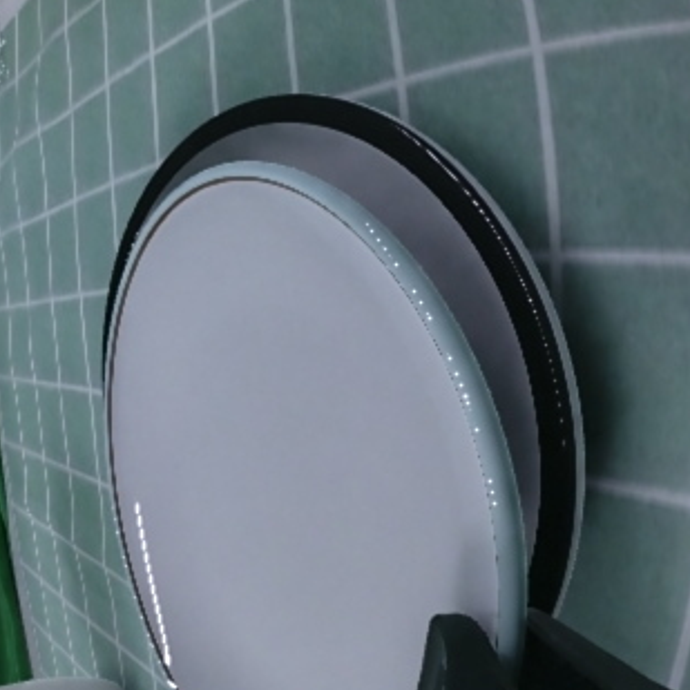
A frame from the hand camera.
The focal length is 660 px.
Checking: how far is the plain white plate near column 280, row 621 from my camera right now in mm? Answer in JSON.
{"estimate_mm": 170}
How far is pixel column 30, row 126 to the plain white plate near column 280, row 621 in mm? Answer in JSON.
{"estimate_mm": 297}
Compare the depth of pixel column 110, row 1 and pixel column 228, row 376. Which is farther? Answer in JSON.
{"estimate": "pixel column 110, row 1"}
